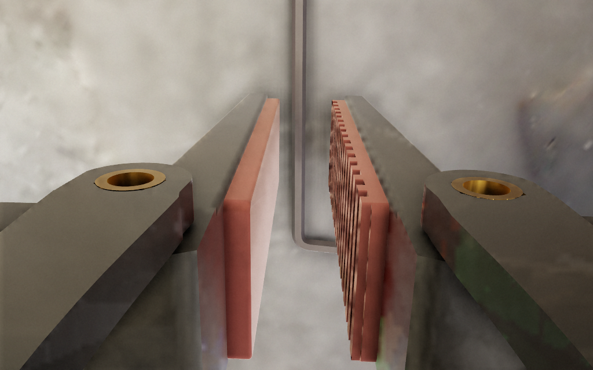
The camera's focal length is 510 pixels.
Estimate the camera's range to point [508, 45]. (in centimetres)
12.9cm

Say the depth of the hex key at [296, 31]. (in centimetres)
12.5cm

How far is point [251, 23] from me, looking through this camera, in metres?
0.128m

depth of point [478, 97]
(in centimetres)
13.3cm

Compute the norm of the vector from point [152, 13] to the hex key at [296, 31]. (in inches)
1.4in

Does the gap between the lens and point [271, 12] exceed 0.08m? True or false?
true

